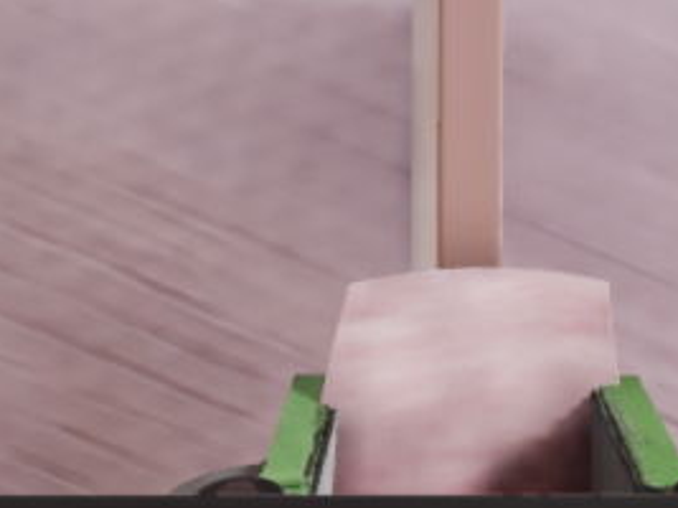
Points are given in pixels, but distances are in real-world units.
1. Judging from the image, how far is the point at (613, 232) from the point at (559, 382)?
0.370 metres
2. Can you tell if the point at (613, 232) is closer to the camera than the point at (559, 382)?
no
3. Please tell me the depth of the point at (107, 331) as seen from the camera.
0.528 metres
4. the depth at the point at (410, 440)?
0.145 metres
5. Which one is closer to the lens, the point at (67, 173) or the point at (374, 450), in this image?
the point at (374, 450)
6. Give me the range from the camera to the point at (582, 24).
0.495 metres
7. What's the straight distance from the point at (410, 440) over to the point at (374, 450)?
0.006 metres
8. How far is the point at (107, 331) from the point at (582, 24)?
0.306 metres
